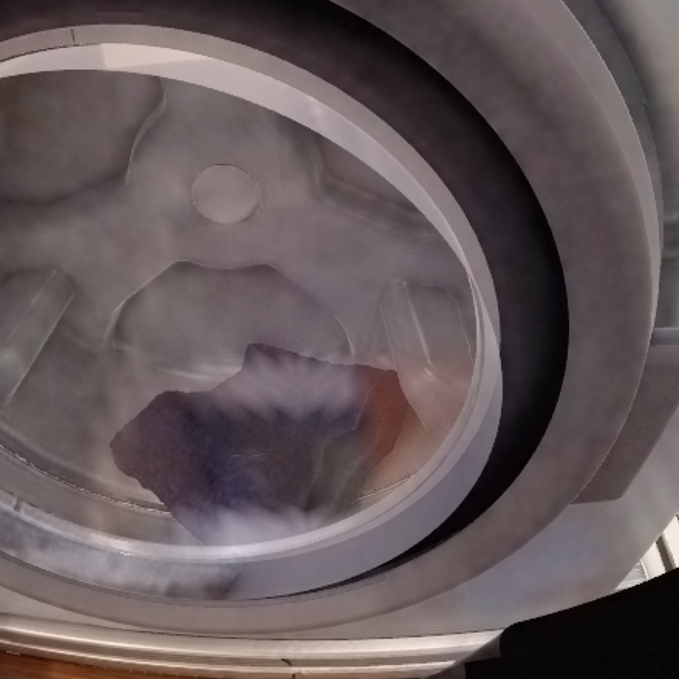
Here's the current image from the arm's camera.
**Which of the spot at column 194, row 617 and the spot at column 562, row 415 is at the greater distance from the camera?**
spot at column 194, row 617

**Which is further off, the spot at column 491, row 6 or the washing machine door @ column 395, row 259?**
washing machine door @ column 395, row 259

**Estimate the distance from the camera to the spot at column 10, row 667. (in m) Leave out the unit.**
0.256

